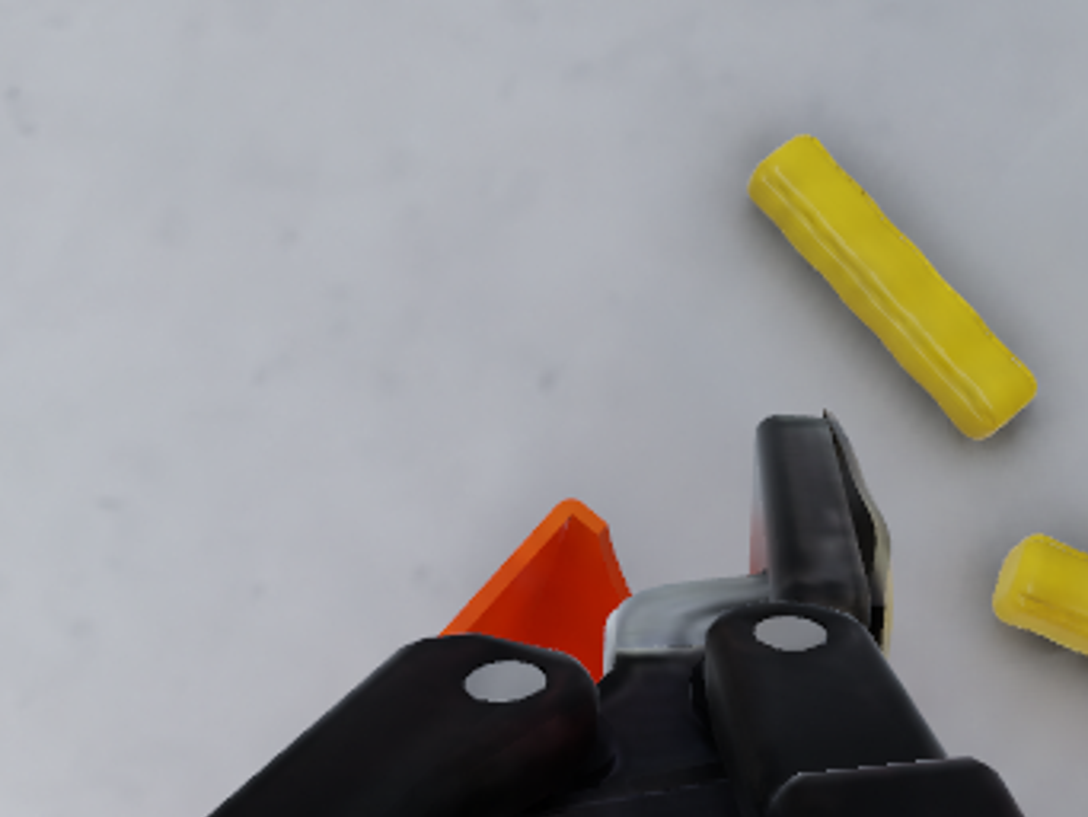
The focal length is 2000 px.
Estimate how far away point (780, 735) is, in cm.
11.5
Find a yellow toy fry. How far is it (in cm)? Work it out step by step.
Position in the image: (907, 311)
Opposite edges: (769, 153), (1011, 417)
Apparent size = √((1011 - 769)² + (417 - 153)²) = 358 px
Physical size ≈ 5.3 cm
Distance = focal length · physical size / apparent size = 2000 · 5.3 / 358 = 29.6 cm
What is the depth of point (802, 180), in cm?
29.8
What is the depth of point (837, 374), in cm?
30.1
